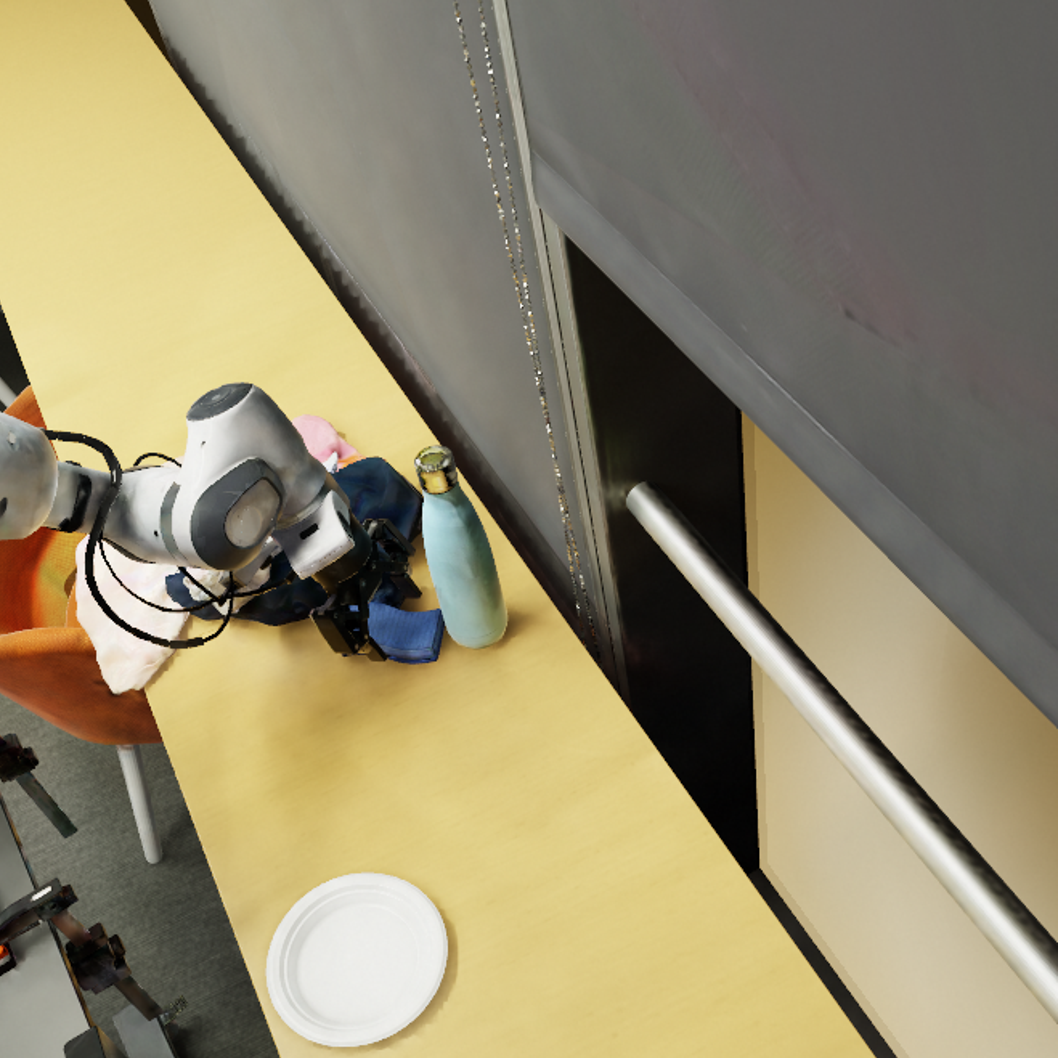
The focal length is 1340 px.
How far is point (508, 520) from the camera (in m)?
1.80
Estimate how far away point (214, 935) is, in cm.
218.0
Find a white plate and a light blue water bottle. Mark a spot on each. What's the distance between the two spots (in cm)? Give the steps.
White plate: at (352, 952), depth: about 127.3 cm
Light blue water bottle: at (451, 561), depth: about 137.3 cm
Gap across the image: about 38.8 cm
Depth gap = 137.3 - 127.3 = 10.0 cm
Total distance = sqrt(gap across the image^2 + depth gap^2) = sqrt(38.8^2 + 10.0^2) = 40.1 cm
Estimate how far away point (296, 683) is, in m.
1.51
